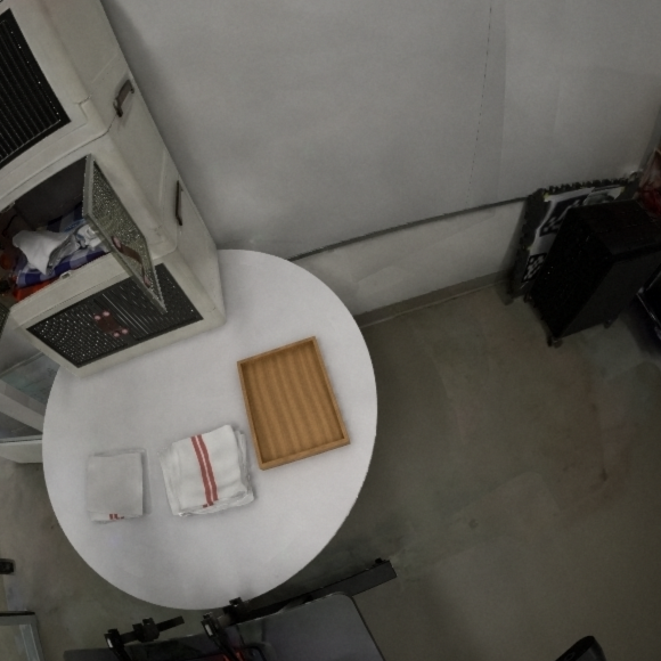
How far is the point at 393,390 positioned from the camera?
1.495 m

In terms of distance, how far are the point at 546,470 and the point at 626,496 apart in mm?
438

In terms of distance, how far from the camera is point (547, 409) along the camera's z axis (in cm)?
134.9

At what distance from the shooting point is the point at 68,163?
412 mm

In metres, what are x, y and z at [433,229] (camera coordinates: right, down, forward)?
(0.371, -0.367, 1.254)

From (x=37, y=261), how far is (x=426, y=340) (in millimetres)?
1463

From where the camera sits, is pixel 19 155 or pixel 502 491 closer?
pixel 19 155

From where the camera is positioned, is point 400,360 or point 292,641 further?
point 400,360

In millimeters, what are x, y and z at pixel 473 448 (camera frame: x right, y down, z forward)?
(568, 466, 1323)

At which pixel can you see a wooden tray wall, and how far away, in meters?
(292, 457), 0.653 meters

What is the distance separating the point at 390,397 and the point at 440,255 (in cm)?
61.2

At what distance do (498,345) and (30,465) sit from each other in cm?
257.0

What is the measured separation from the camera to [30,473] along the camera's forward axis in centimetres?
146.2

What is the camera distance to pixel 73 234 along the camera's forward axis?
638 millimetres

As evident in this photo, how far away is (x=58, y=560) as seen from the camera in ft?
3.975

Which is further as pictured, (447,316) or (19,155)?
(447,316)

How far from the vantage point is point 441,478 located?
1284mm

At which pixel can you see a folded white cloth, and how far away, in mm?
(121, 481), 677 mm

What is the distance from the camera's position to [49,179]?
641 mm
